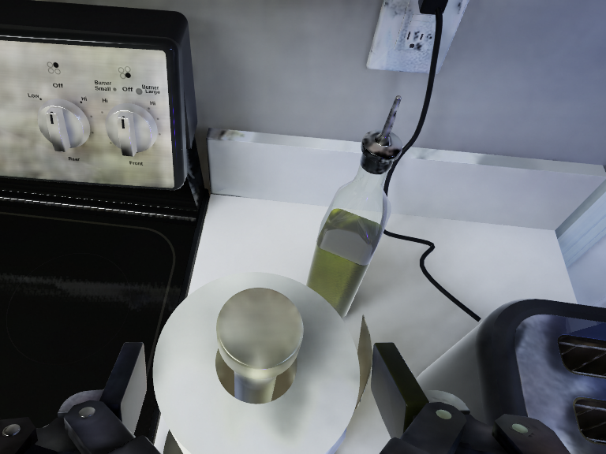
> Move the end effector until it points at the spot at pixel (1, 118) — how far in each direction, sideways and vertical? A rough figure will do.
Left: 25 centimetres and up: 8 centimetres.
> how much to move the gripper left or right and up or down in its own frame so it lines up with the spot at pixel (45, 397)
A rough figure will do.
Left: 22 centimetres and down: 22 centimetres.
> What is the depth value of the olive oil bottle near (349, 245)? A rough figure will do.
44 centimetres.
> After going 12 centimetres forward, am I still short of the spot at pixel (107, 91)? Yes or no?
Yes.
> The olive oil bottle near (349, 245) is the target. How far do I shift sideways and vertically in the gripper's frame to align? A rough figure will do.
Right: 10 centimetres and down: 4 centimetres.
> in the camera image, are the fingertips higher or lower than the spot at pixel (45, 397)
Higher.
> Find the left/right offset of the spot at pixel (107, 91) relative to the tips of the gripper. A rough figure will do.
Left: 14 centimetres.
